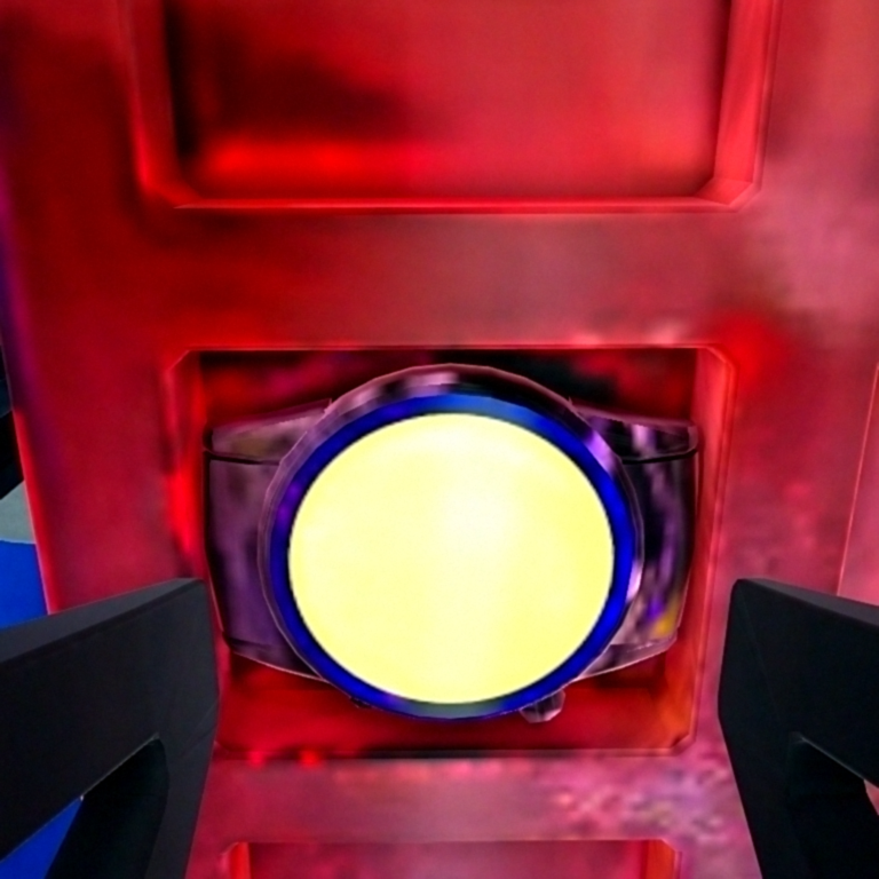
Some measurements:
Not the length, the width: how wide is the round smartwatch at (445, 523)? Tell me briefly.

Roughly 5.4 centimetres.

